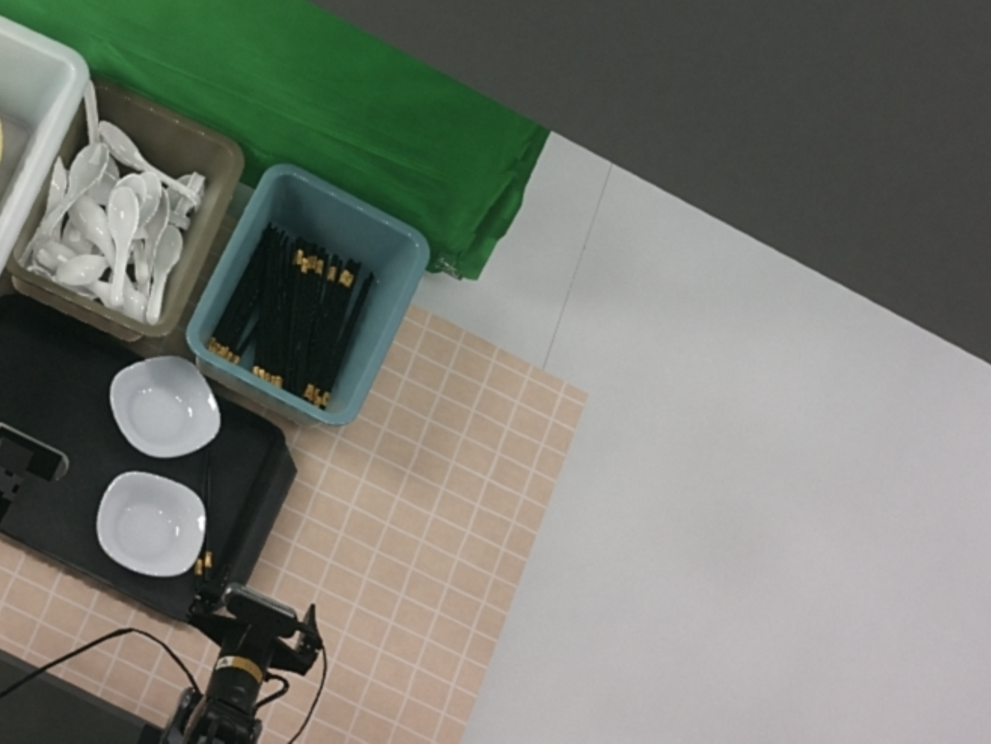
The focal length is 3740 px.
(1) I'd like to know the distance between the blue box @ column 389, row 237 and the white bowl @ column 189, row 417. (Unit: feet) No need to be exact.
Solution: Approximately 1 foot
